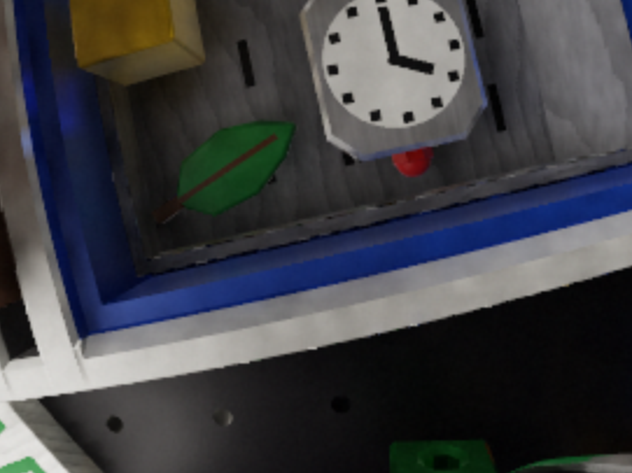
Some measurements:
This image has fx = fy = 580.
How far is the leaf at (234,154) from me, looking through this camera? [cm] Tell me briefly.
It's roughly 11.3 centimeters from the lens.
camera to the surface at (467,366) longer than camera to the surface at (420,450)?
Yes
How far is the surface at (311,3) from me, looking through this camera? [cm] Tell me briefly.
Looks like 9.3 centimeters.
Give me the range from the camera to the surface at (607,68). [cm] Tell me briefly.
Depth: 10.3 centimeters.
